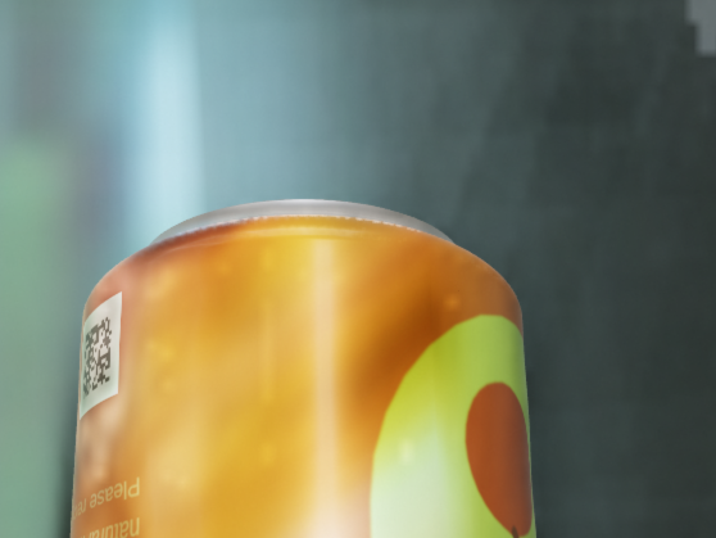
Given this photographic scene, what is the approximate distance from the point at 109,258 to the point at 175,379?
0.092 metres

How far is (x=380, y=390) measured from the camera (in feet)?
0.601

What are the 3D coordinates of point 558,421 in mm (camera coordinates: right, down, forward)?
(36, 28, 265)

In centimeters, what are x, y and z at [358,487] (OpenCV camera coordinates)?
(0.0, 2.7, 17.7)

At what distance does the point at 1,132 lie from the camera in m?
0.283

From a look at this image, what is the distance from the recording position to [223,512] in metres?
0.176

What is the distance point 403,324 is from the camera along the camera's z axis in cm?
18.8

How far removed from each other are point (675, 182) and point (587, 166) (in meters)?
0.017

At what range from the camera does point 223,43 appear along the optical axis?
0.293m

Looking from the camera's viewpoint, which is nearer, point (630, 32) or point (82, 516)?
point (82, 516)

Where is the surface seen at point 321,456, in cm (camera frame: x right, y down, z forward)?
(-0.4, 2.3, 17.8)

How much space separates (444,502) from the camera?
18.1cm

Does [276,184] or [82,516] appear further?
[276,184]

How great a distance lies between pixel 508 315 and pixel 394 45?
0.104 m

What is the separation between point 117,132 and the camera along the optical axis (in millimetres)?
284

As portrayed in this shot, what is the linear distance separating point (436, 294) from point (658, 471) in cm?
8.8

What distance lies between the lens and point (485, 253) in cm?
27.8

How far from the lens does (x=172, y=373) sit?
187 mm

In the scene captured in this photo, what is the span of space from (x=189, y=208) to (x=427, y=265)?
95 mm
